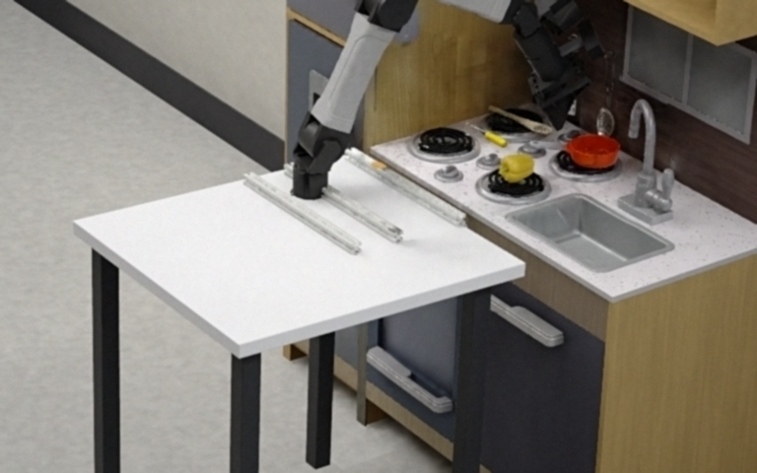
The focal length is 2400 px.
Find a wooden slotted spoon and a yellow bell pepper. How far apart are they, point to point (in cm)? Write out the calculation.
Wooden slotted spoon: at (526, 123), depth ≈ 448.8 cm
Yellow bell pepper: at (519, 170), depth ≈ 425.0 cm
Difference in the image plane ≈ 9.9 cm
Depth difference = 448.8 − 425.0 = 23.8 cm
Straight-line distance = √(difference in the image plane² + depth difference²) = √(9.9² + 23.8²) = 25.8 cm
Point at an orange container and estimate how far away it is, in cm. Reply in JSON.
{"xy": [592, 153], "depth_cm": 438.0}
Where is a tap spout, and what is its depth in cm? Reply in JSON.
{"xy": [650, 157], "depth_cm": 416.2}
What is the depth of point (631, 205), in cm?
420.5
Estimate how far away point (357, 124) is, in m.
4.453
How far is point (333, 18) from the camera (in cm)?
443.0
